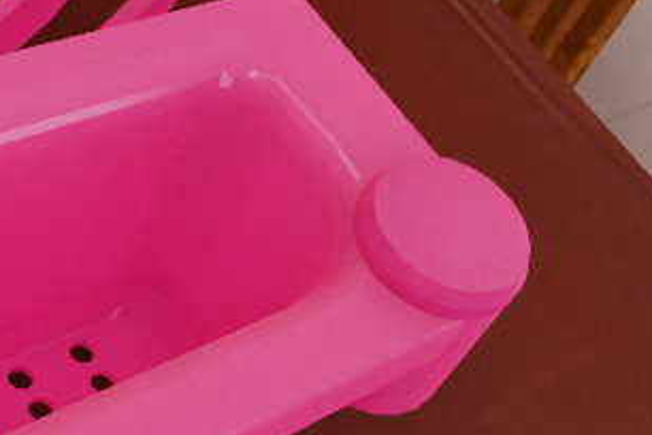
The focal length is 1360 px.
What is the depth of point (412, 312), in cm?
20.9
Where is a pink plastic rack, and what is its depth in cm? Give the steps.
Pixel: (416, 216)
Edges: (363, 189), (521, 285)
Size in pixels = √((521 − 363)² + (285 − 189)²) = 185 px
Physical size ≈ 2.9 cm
Depth = focal length × physical size / size in pixels = 1360 × 2.9 / 185 = 21.3 cm
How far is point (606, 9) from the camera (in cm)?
134.4
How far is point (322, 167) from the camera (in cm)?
22.7
